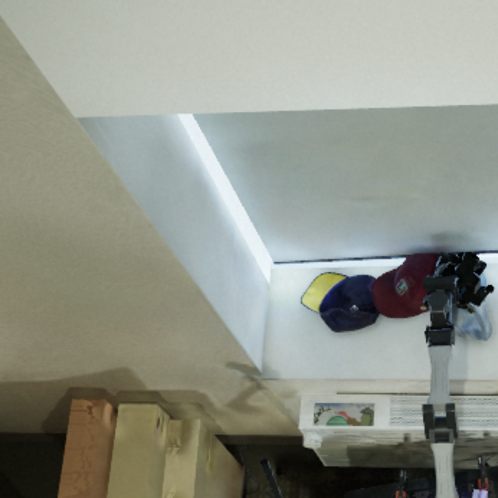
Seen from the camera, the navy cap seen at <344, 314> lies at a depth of 3.9 meters.
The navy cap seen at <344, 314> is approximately 0.2 meters in width.
